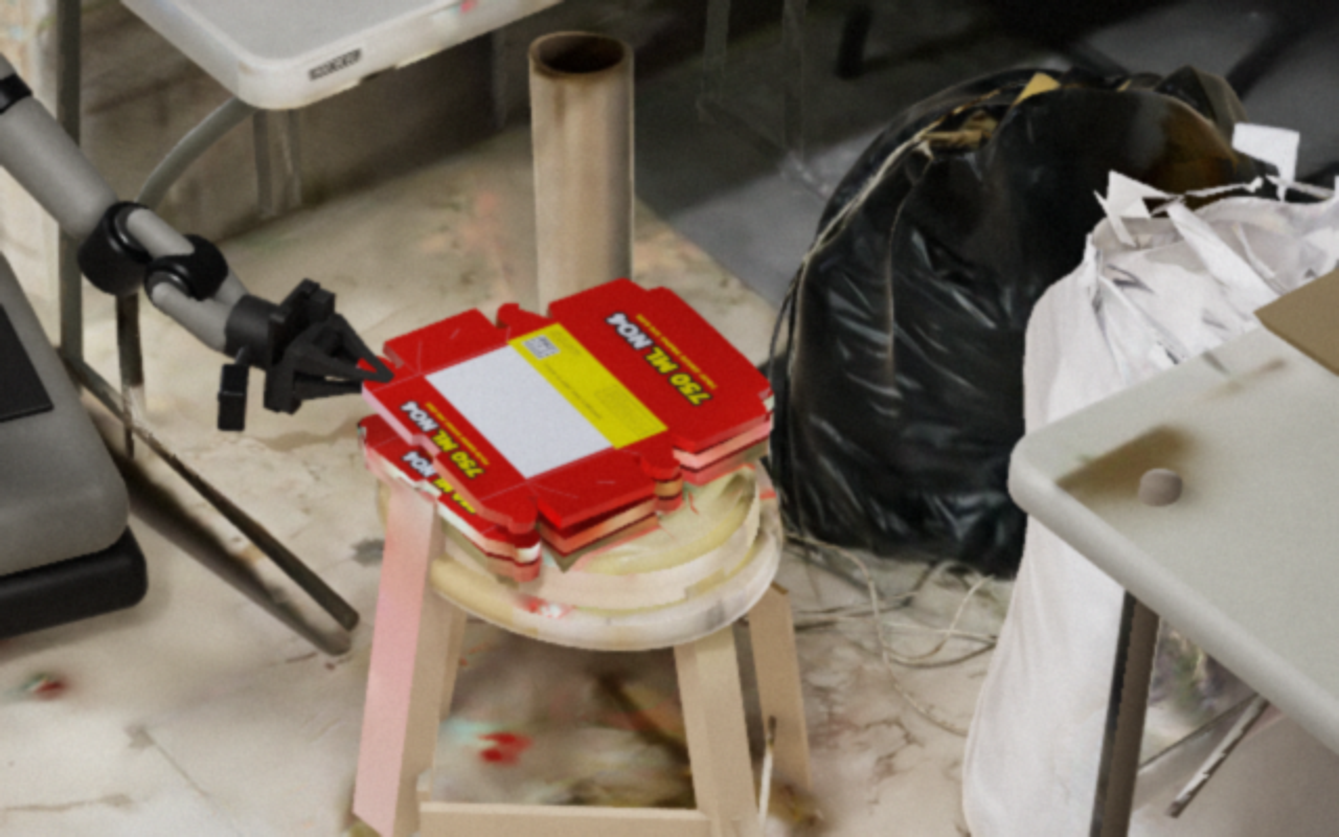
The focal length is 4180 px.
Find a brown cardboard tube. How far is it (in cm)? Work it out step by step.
Location: (574, 91)
Edge pixels: (534, 174), (633, 174)
Span in pixels = 633 − 534 = 99 px
Real span ≈ 9.9 cm
Depth = focal length × real span / span in pixels = 4180 × 9.9 / 99 = 418.0 cm
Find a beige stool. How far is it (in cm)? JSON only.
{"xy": [672, 593], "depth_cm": 346.7}
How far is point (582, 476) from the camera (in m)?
3.43
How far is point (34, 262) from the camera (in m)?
4.45
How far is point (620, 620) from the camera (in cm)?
345.3
